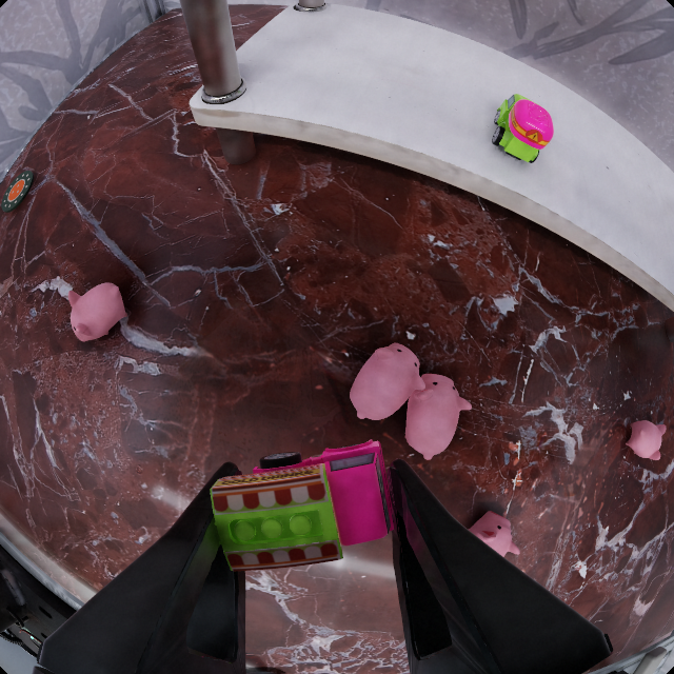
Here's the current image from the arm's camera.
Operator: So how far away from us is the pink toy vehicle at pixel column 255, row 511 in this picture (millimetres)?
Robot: The pink toy vehicle at pixel column 255, row 511 sits about 67 mm away.
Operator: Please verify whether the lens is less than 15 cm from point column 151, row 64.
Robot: No.
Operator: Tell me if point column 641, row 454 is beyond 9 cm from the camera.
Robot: Yes.
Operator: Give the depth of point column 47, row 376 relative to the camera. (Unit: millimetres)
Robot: It's about 174 mm away.
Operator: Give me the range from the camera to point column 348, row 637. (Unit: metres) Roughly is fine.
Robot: Approximately 0.15 m.
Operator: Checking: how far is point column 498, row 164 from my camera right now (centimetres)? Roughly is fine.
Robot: 15 cm, roughly.
